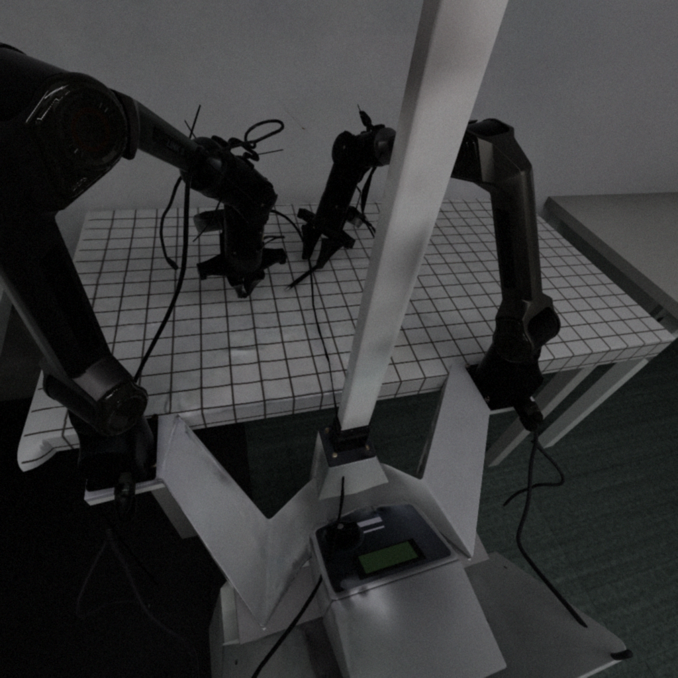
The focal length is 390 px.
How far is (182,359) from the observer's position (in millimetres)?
649

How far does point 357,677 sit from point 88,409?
0.38 meters

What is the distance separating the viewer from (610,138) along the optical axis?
44.93 inches

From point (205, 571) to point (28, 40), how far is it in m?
1.25

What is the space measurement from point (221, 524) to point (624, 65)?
54.26 inches

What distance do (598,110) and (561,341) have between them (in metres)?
0.73

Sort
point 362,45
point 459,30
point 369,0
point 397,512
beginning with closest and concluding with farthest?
point 459,30
point 397,512
point 369,0
point 362,45

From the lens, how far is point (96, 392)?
1.262 ft

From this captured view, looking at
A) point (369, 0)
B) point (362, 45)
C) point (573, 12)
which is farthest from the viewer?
point (573, 12)

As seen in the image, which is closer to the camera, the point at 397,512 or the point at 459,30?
the point at 459,30

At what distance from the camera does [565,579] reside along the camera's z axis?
3.892 ft

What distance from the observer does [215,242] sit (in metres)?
0.88

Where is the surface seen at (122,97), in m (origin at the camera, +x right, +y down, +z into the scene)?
(-0.157, -0.175, 0.279)

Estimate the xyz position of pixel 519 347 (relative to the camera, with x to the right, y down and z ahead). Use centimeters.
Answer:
(26.4, 1.2, 56.3)

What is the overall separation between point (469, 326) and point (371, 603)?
0.54 metres

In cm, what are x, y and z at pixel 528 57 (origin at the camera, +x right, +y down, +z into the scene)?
(44.5, -66.1, 90.5)

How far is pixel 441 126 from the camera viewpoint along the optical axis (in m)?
0.24

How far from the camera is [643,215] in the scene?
123.3 cm

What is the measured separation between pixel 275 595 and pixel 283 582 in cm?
1.9

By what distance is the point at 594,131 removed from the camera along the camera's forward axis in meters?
1.11

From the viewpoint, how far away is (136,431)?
0.47 metres

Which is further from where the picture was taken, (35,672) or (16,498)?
(16,498)

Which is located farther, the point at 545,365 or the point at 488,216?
the point at 488,216
